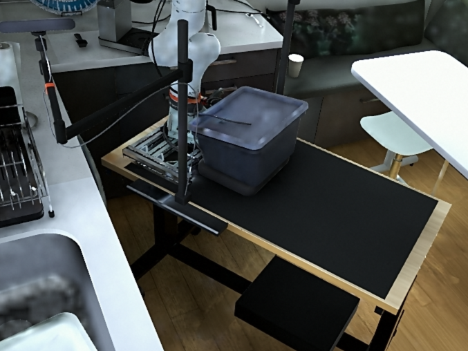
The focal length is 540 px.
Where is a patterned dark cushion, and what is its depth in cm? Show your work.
Location: (355, 22)
Endpoints: (354, 7), (359, 54)
Apparent span = √((359 − 354)² + (54 − 7)²) = 47 px
Real span ≈ 31.4 cm
Distance from the camera = focal length × real span / apparent span = 540 × 31.4 / 47 = 360.8 cm
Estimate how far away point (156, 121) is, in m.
2.663
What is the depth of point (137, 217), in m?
2.886
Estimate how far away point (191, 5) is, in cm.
173.7
